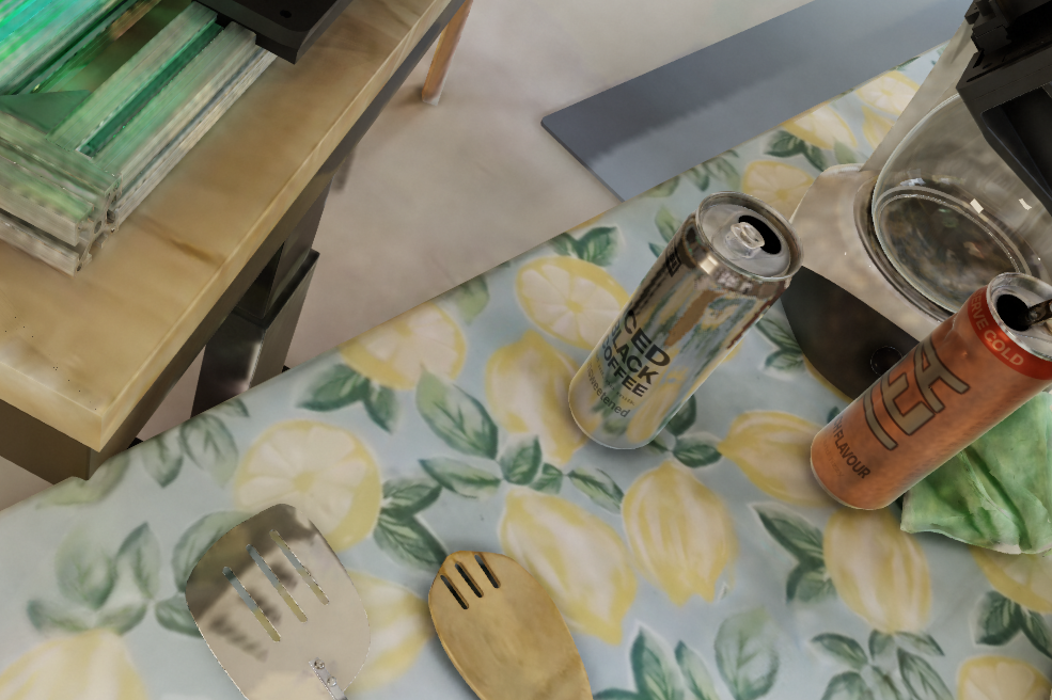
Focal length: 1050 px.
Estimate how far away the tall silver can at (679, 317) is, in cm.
54.8
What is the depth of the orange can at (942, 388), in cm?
53.9
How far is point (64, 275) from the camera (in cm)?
47.6
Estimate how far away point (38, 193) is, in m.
0.45
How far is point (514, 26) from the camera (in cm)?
213.0
